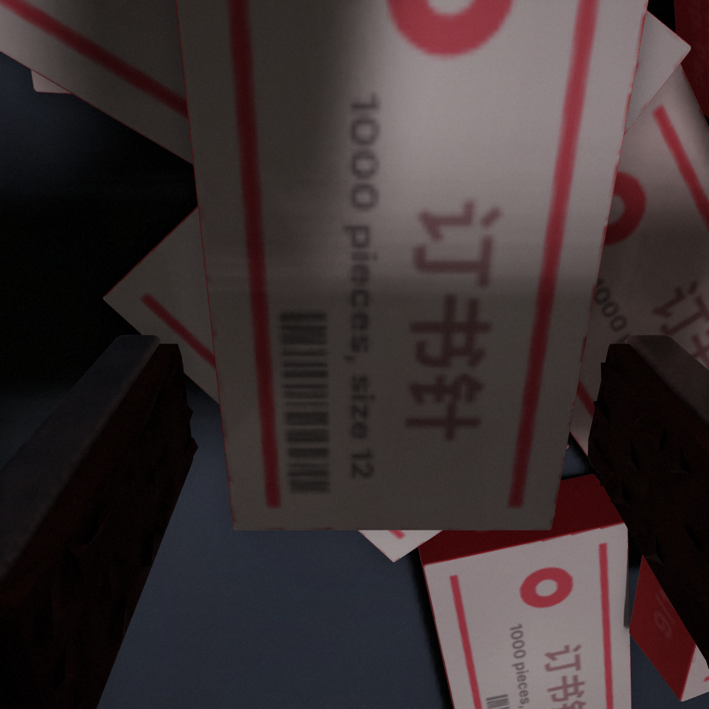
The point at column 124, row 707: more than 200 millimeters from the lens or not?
no

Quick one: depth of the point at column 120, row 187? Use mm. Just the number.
100

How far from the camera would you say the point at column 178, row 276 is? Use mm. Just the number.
91

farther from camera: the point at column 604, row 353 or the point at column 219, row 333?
point at column 604, row 353

